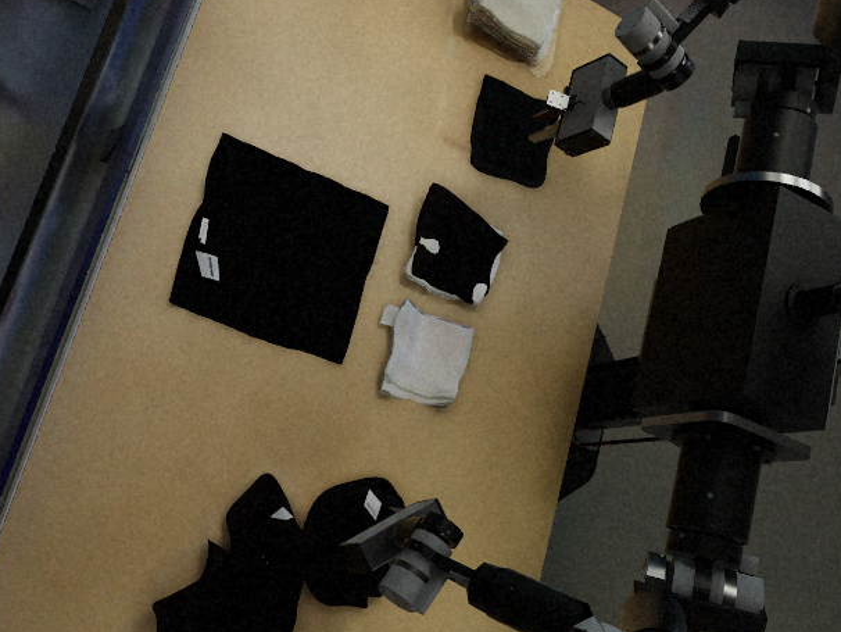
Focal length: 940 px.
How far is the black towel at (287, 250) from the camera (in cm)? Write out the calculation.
Real size ≈ 30.8 cm
Endpoints: (191, 220), (366, 276)
Apparent size = sqrt((366 - 191)^2 + (276 - 220)^2) = 184 px
Depth = focal length * real size / apparent size = 940 * 30.8 / 184 = 157.3 cm
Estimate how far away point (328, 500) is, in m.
1.536
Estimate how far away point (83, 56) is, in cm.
143.2
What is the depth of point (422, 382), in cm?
164.3
